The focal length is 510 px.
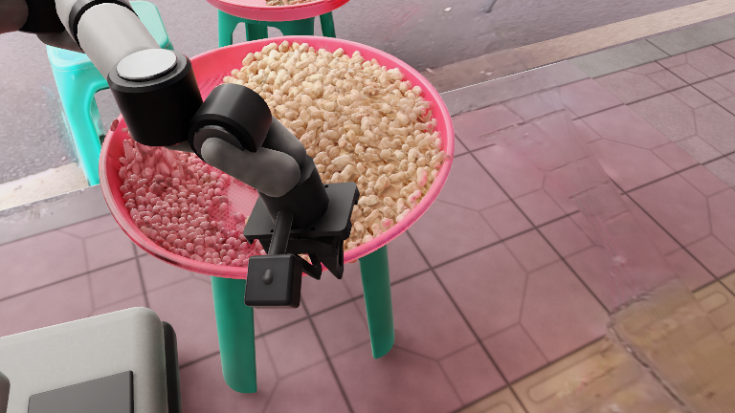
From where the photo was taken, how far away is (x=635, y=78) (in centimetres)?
178.6

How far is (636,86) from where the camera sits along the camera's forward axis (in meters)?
1.755

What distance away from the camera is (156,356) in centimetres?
85.7

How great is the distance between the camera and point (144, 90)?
37.6cm

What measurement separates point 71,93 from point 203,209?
700 mm

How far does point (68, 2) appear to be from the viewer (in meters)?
0.498

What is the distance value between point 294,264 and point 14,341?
0.701m

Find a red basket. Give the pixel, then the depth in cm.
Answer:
[233,58], 92.1 cm

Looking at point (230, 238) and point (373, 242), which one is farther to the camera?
point (230, 238)

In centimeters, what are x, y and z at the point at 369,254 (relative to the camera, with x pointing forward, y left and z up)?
(82.2, -0.4, -7.8)

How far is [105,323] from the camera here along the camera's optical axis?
871 millimetres

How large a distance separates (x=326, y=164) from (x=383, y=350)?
47.9cm

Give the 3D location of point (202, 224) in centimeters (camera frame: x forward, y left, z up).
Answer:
(69.5, 22.5, -2.4)

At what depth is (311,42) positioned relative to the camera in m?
0.930

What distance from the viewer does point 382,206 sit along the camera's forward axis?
2.249ft

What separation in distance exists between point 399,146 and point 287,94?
22.4cm

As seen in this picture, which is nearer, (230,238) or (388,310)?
(230,238)
